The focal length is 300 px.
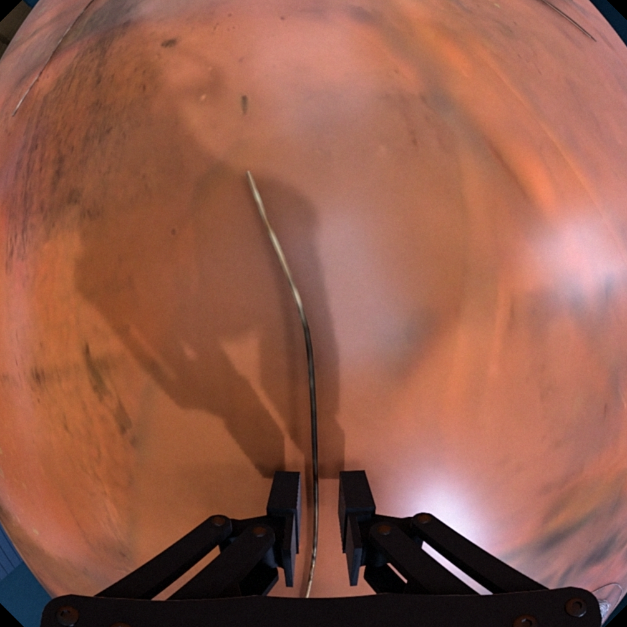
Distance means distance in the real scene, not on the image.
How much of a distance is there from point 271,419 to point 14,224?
15.9cm

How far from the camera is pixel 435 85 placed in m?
0.089

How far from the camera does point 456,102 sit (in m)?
0.089

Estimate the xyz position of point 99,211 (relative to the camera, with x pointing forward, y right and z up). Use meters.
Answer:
(0.090, -0.084, 0.040)

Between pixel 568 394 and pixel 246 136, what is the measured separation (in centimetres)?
16.6

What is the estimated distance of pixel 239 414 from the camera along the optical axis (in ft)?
0.298

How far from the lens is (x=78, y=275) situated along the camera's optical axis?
0.090 meters

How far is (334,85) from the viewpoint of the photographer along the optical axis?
89mm

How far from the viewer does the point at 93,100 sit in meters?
0.088

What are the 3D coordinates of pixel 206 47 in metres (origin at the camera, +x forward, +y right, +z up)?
(0.088, -0.048, 0.120)

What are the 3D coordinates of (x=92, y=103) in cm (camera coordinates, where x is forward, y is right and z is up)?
(8.8, -10.8, 10.2)

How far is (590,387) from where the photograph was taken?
9.1cm

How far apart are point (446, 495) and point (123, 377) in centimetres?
13.0

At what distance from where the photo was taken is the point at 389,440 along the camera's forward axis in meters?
0.091

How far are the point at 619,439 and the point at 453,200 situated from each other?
6.69 inches

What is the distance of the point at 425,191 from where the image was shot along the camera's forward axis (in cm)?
9.0

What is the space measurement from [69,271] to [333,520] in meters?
0.142

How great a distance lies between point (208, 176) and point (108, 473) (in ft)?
0.413
